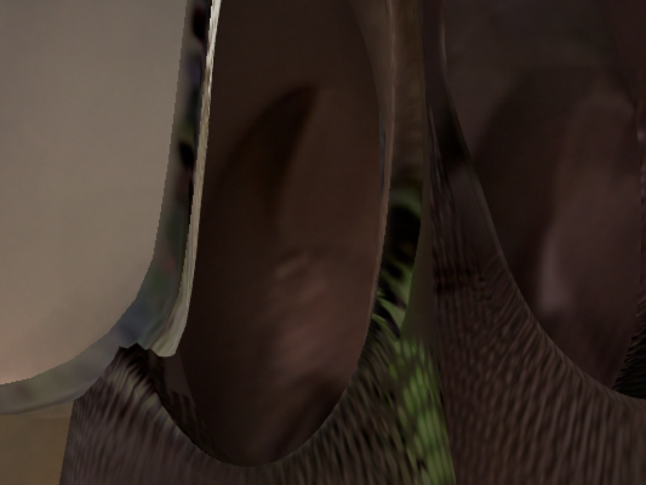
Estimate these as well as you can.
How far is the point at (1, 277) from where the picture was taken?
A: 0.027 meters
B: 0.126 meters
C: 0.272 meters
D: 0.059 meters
B

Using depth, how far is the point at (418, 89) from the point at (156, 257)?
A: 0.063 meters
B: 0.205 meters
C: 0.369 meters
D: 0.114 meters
A

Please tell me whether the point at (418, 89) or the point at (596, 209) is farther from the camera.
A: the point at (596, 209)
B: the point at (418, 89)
A

